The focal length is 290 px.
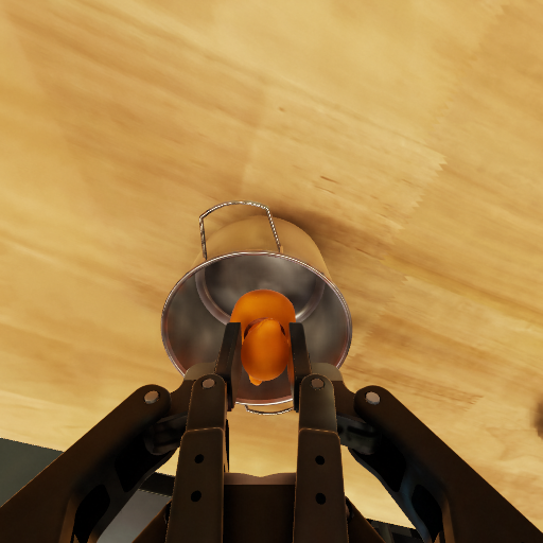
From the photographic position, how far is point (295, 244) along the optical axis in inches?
6.03

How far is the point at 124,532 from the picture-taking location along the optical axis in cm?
39.0

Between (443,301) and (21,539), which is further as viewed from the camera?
(443,301)

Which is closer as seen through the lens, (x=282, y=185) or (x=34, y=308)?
(x=282, y=185)

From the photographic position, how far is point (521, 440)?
0.292 m

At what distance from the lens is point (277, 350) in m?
0.133

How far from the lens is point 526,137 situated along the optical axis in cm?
16.9

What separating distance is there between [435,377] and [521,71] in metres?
0.220

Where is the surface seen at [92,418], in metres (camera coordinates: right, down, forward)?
(-0.167, 0.137, 0.274)

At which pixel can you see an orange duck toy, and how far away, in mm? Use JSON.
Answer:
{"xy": [264, 339], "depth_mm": 134}

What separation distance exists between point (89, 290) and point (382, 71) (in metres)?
0.232

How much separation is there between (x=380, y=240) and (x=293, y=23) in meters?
0.130

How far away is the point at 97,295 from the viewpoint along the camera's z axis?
0.215 meters

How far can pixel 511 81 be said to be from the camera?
0.157m

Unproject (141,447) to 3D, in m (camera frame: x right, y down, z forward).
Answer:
(-0.048, 0.065, 0.108)

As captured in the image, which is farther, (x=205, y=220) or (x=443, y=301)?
(x=443, y=301)

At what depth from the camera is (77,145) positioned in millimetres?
170

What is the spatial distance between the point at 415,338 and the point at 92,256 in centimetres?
24.8
